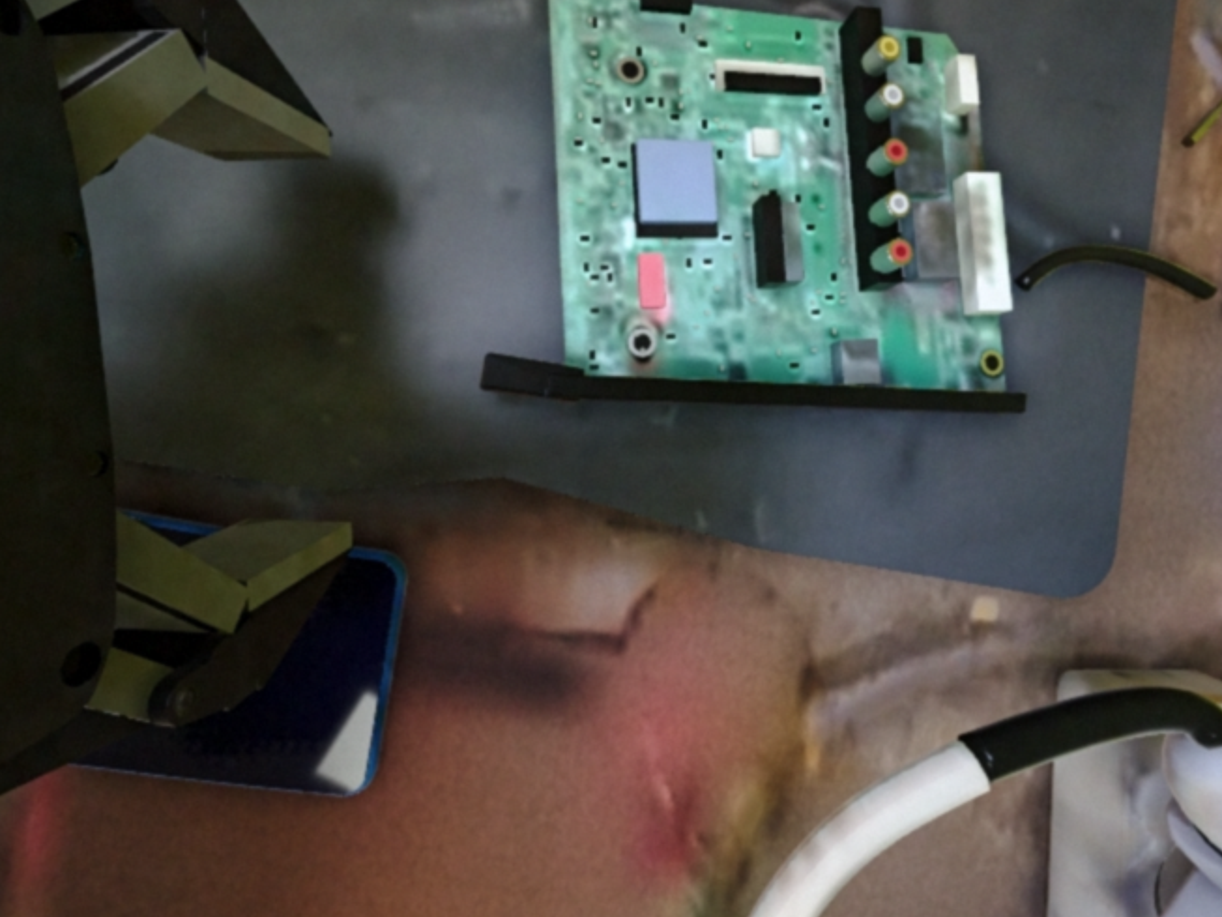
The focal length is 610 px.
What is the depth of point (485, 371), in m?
0.167
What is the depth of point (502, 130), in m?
0.201
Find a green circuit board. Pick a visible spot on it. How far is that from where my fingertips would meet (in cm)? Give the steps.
Where the fingertips would meet: at (320, 345), depth ≈ 15.7 cm
Green circuit board: at (760, 173), depth ≈ 19.5 cm
Ahead = object depth − fingertip depth = 19.5 − 15.7 = 3.8 cm
Right of the fingertips ≈ 12.2 cm
Down from the fingertips ≈ -5.9 cm
Straight-line distance = √(ahead² + right² + down²) = √(3.8² + 12.2² + (-5.9)²) = 14.1 cm
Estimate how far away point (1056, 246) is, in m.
0.215
